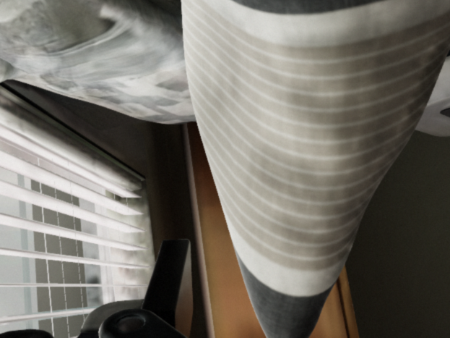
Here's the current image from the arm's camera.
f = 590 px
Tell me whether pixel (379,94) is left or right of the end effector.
Right!
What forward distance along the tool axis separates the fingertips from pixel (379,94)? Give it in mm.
About 33 millimetres along the axis.
